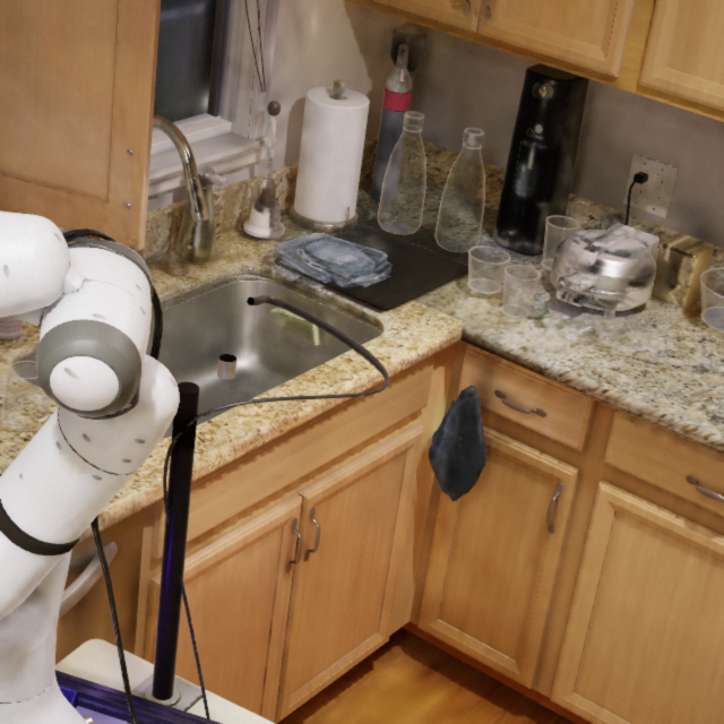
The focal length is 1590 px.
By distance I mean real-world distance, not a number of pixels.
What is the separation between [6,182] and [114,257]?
67.9 cm

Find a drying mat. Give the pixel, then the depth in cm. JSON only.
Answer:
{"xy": [381, 301], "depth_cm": 333.5}

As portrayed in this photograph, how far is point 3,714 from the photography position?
73.49 inches

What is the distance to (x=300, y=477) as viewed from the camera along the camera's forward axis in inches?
119.20

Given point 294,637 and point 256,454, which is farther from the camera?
point 294,637

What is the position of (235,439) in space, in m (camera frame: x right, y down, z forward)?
(-0.220, 0.135, 2.772)

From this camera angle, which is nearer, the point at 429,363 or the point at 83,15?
the point at 83,15

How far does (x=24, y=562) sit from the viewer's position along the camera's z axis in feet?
5.666

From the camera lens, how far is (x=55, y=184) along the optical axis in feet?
7.381

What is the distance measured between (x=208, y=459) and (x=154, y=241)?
32.28 inches

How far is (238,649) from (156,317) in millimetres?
1442

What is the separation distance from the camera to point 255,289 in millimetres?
3452

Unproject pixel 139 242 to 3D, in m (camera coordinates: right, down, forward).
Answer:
(-0.313, -0.168, 2.232)

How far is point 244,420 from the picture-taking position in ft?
9.301

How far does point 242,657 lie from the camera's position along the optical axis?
3.116 meters

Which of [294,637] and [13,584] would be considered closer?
[13,584]

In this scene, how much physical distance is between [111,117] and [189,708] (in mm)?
824

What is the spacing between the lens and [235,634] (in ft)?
10.040

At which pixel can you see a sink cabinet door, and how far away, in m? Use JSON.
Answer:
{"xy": [360, 546], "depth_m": 3.349}
